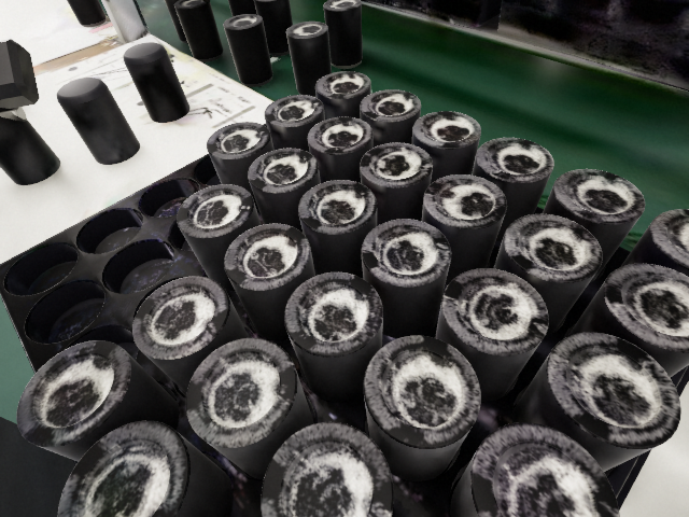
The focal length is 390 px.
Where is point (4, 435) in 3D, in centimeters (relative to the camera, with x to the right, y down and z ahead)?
(-27.3, 14.2, 31.7)

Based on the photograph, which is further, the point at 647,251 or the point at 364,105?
the point at 364,105

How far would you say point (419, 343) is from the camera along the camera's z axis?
226 millimetres

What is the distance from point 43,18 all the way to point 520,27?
108.2 centimetres

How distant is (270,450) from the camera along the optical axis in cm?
21.6

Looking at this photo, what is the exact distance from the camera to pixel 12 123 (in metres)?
0.470

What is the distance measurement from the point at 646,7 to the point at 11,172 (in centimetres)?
86.3

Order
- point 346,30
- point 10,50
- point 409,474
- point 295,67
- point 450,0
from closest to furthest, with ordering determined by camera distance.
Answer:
point 409,474 → point 10,50 → point 295,67 → point 346,30 → point 450,0

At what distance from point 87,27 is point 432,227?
101.2 centimetres

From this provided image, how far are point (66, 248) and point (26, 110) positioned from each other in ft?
1.381

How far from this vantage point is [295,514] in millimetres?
178

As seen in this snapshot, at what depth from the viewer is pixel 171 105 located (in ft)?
1.900

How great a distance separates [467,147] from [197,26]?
596 millimetres

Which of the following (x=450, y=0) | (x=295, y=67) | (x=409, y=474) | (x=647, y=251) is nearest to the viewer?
(x=409, y=474)

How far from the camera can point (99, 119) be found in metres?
0.489

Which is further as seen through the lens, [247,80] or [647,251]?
[247,80]

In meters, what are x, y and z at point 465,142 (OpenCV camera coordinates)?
(0.106, -0.101, 0.345)

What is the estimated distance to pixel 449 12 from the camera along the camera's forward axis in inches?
29.28

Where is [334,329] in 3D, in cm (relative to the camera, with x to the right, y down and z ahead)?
(-0.6, 4.2, 23.8)

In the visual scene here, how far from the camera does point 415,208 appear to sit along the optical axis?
0.338 meters

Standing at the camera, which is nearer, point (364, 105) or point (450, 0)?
point (364, 105)

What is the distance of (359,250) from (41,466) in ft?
1.099

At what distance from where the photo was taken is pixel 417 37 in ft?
2.476
